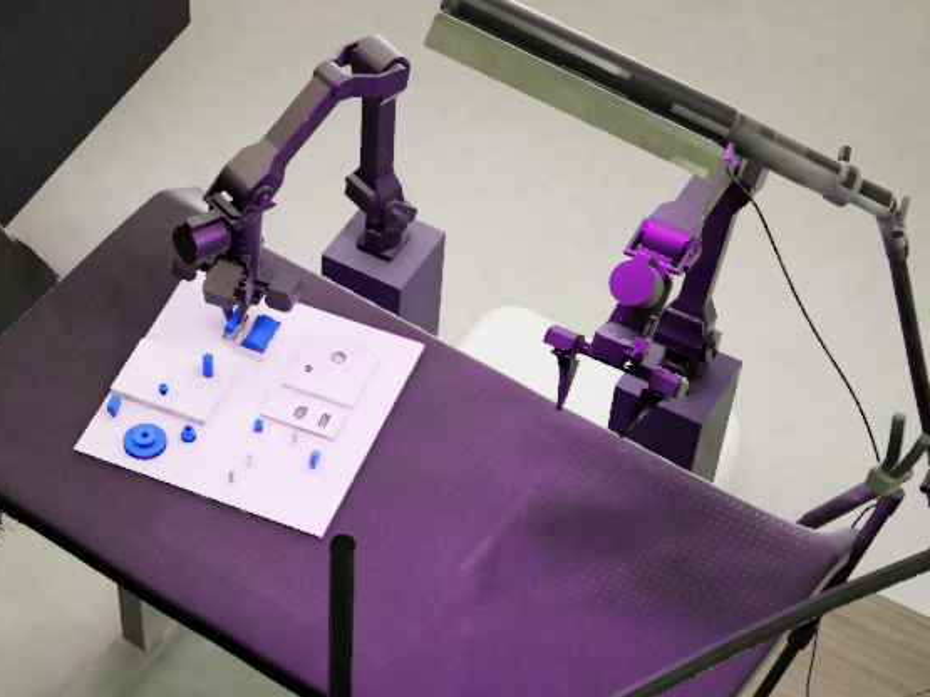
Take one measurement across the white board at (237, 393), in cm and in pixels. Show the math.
Physical size ≈ 38.1 cm
Opposite edges: (130, 355), (373, 442)
Size in pixels = √((373 − 130)² + (442 − 355)²) = 258 px
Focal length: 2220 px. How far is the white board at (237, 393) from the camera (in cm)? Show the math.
Distance = focal length × physical size ÷ size in pixels = 2220 × 38.1 ÷ 258 = 327.8 cm
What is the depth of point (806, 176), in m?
2.521
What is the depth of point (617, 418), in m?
3.278
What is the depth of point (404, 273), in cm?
336.6
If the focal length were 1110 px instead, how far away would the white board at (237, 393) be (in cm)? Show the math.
Distance = focal length × physical size ÷ size in pixels = 1110 × 38.1 ÷ 258 = 163.9 cm
